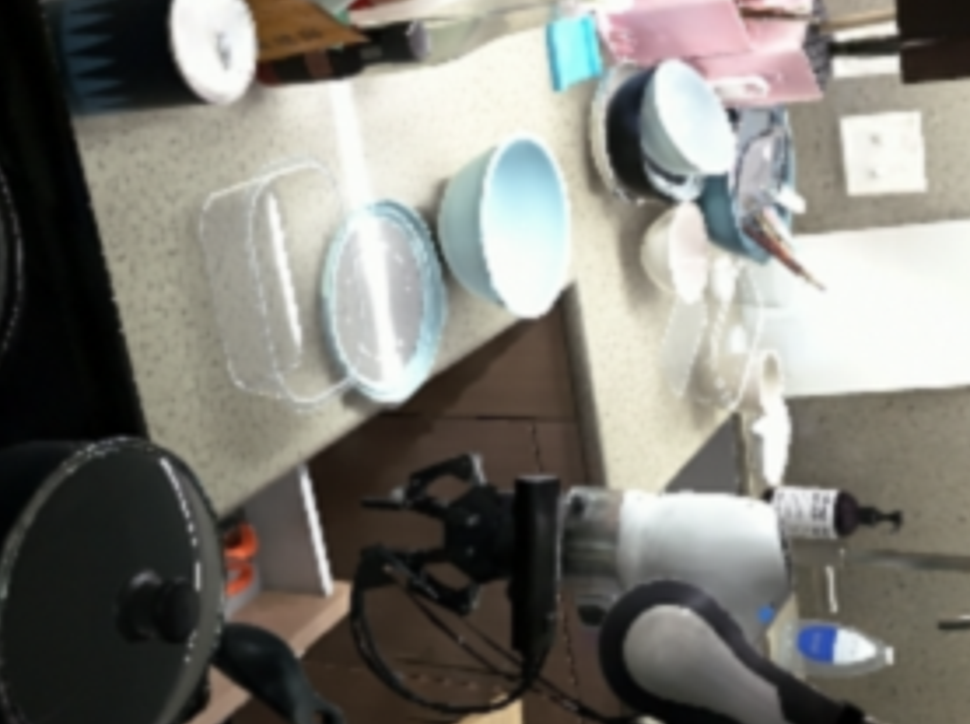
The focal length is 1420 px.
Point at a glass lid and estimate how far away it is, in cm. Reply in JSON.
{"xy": [78, 547], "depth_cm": 79.5}
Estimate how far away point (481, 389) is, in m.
1.844
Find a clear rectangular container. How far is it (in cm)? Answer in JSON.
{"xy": [316, 379], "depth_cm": 119.5}
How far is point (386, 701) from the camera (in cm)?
211.2
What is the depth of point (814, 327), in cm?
214.7
